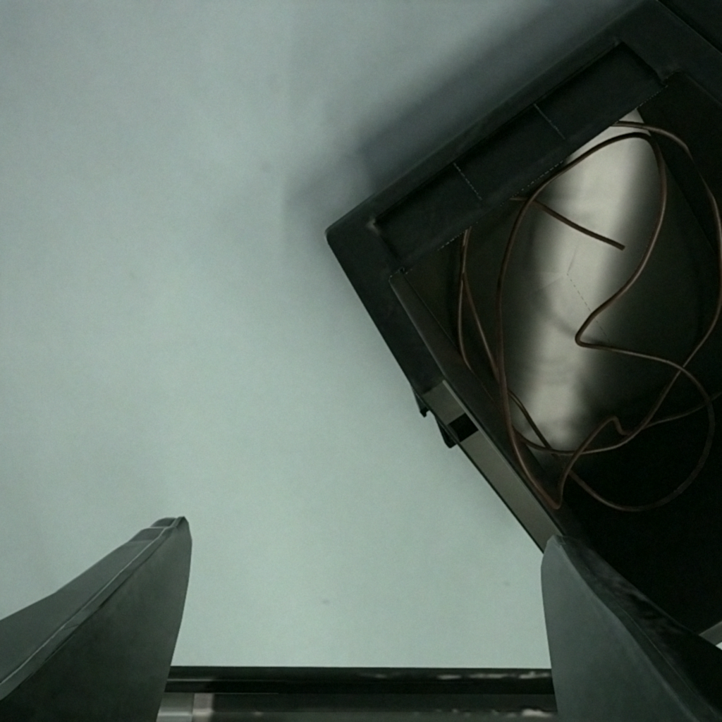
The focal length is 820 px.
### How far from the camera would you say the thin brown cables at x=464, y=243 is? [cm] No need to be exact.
About 28 cm.

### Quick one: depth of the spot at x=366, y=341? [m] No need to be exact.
About 0.31 m.

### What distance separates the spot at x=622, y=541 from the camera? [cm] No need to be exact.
About 32 cm.

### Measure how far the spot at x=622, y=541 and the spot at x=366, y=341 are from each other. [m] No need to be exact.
About 0.13 m.

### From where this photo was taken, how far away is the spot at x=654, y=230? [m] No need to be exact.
About 0.25 m.

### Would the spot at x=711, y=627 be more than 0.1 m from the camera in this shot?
Yes.

